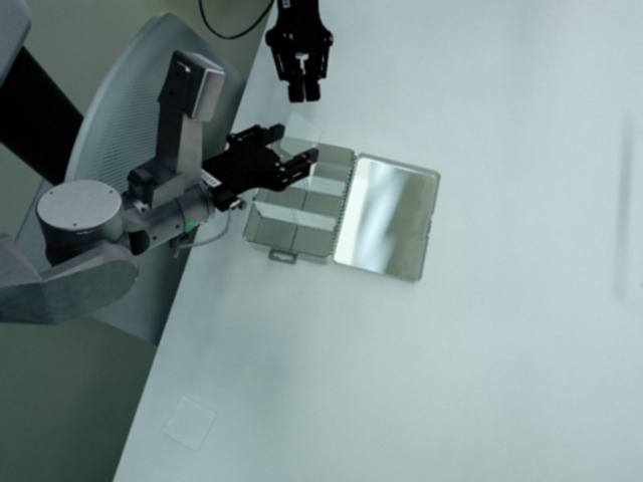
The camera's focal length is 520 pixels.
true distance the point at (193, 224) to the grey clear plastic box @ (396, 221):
30 cm
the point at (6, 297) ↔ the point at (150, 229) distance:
13 cm
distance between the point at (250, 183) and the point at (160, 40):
28 cm
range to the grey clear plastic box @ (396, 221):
70 cm
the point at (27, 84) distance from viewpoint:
75 cm
